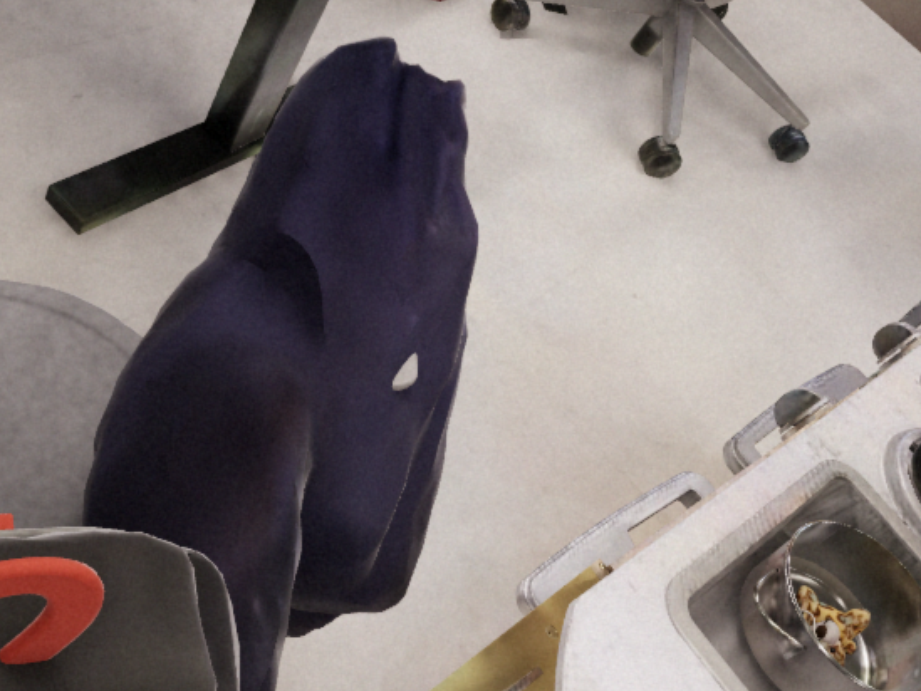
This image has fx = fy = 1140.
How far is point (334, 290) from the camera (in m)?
0.677
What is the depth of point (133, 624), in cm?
37.1
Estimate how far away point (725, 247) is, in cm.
196.6
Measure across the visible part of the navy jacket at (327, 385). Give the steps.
Physical span ≈ 21.6 cm
Endpoints: (172, 292), (444, 456)
Span in pixels = √((444 - 172)² + (456 - 292)²) = 318 px
